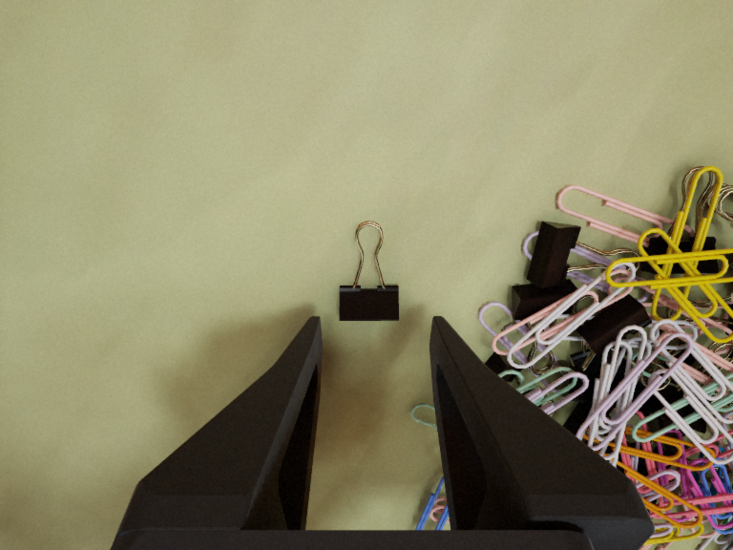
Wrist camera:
Relative to where the hand is now, is the point at (x=59, y=200) left or right? left
closest to fingertips? the binder clip @ (x=366, y=304) / the point at (x=417, y=375) binder clip @ (x=366, y=304)
Does aligning the hand with the point at (x=665, y=293) involve moving right? Reply YES or NO. YES.
Given the gripper's current pointing direction, how far ahead of the fingertips is the point at (x=59, y=200) in centimeters? Digits only. 2
Find the distance between the point at (x=665, y=293) and the camera. Answer in centimeters. Digits only. 16
